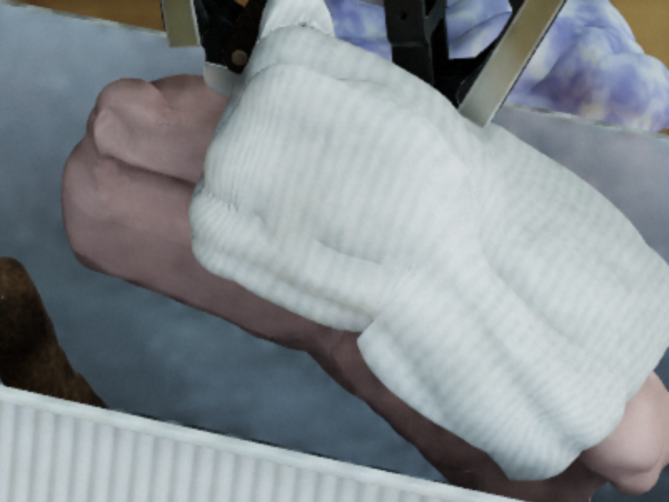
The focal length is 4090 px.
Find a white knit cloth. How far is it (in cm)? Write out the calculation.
Position in the image: (454, 261)
Endpoints: (225, 107), (637, 392)
Size in the image = √((637 - 225)² + (392 - 107)²) = 501 px
Physical size ≈ 15.9 cm
Distance from the camera = focal length · physical size / size in the image = 4090 · 15.9 / 501 = 129.8 cm
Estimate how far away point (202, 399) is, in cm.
154.7
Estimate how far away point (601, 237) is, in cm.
129.0
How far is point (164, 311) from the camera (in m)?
1.54
